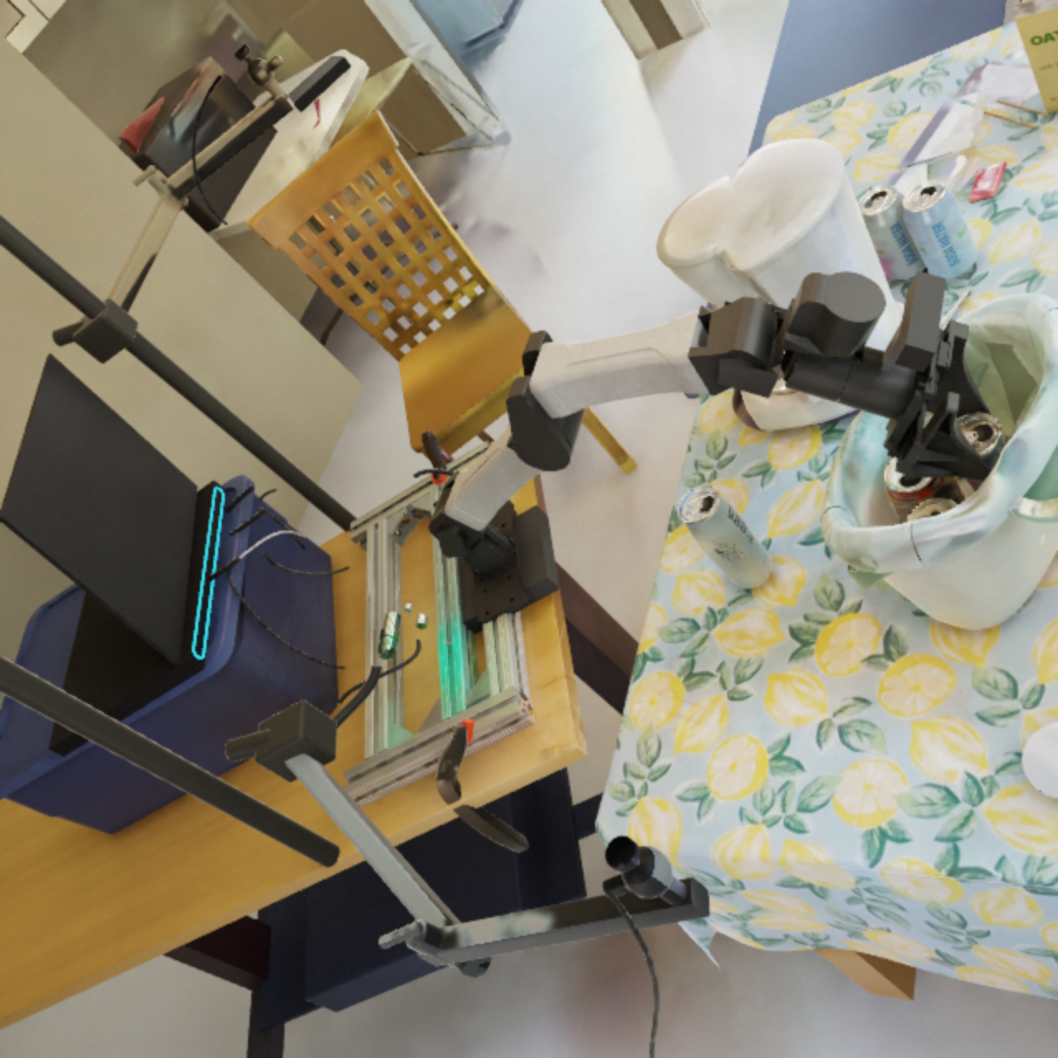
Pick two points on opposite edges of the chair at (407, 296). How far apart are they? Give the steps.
Real span ≈ 76.0 cm
Opposite edges: (311, 165), (497, 418)
Span in pixels = √((497 − 311)² + (418 − 165)²) = 314 px
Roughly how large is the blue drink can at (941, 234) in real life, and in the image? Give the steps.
Real span ≈ 13.0 cm
Opposite edges: (919, 184), (959, 275)
Span in pixels = √((959 − 919)² + (275 − 184)²) = 99 px
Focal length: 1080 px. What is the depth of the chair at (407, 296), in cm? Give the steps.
Depth = focal length × real span ÷ span in pixels = 1080 × 76.0 ÷ 314 = 261.4 cm
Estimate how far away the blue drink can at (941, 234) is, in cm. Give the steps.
Depth = focal length × real span ÷ span in pixels = 1080 × 13.0 ÷ 99 = 141.8 cm
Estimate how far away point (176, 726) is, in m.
1.511
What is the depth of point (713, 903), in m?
1.259
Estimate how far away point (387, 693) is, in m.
1.455
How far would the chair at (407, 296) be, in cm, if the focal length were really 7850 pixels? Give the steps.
Depth = focal length × real span ÷ span in pixels = 7850 × 76.0 ÷ 314 = 1900.0 cm
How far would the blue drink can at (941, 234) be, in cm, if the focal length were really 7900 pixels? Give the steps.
Depth = focal length × real span ÷ span in pixels = 7900 × 13.0 ÷ 99 = 1037.4 cm
